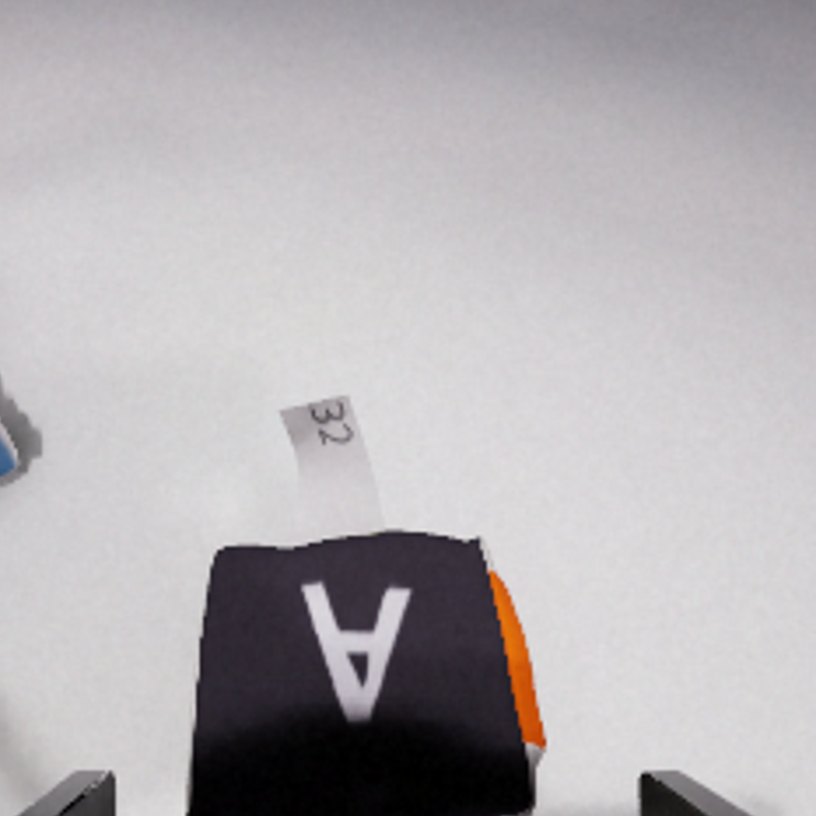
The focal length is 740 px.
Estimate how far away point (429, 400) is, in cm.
33.8
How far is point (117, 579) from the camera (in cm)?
28.4
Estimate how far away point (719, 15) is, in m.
0.585
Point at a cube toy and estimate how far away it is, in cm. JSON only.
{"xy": [351, 751], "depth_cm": 16.3}
